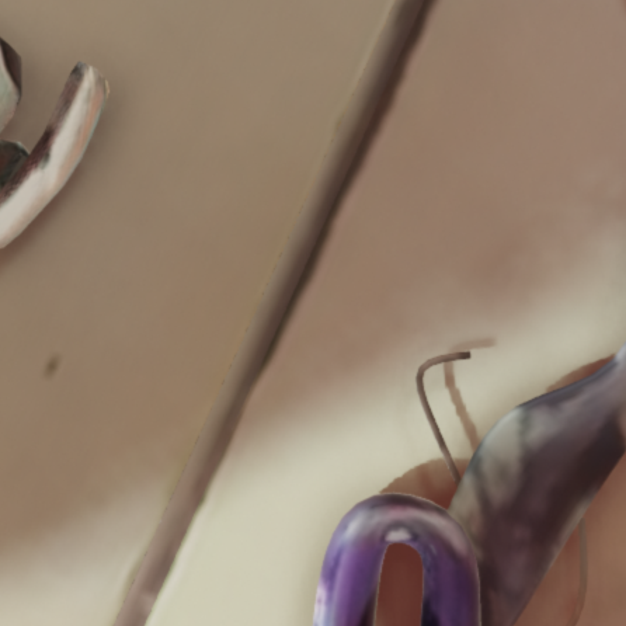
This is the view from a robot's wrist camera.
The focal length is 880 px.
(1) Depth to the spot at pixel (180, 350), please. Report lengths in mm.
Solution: 131 mm.
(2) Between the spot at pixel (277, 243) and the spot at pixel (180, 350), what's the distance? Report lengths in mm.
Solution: 21 mm.
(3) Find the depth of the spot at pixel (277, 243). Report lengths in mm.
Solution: 132 mm.
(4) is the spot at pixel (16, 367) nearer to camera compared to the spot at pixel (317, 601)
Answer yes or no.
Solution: No.
